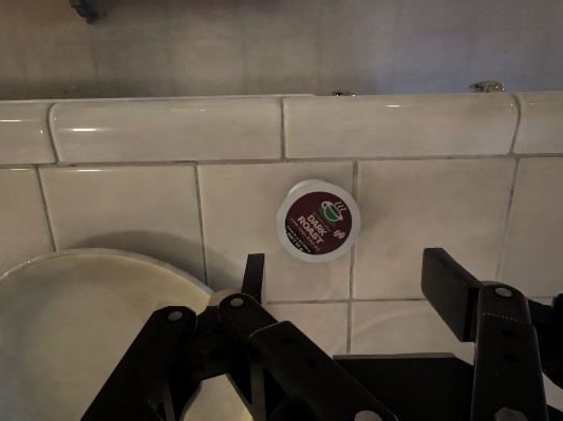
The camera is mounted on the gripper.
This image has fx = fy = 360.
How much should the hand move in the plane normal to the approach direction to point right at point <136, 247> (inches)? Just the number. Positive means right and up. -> -5.2, -1.3
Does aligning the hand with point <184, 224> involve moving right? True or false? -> False
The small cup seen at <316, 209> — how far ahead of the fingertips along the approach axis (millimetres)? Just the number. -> 50
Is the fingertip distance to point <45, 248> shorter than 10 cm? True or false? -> False
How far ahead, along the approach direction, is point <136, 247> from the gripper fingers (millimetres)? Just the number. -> 96
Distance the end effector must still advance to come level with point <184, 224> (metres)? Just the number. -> 0.096
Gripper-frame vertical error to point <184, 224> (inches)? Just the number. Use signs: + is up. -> -0.6
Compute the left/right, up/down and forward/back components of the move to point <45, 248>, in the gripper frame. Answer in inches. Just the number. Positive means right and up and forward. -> -7.9, -1.3, 3.8
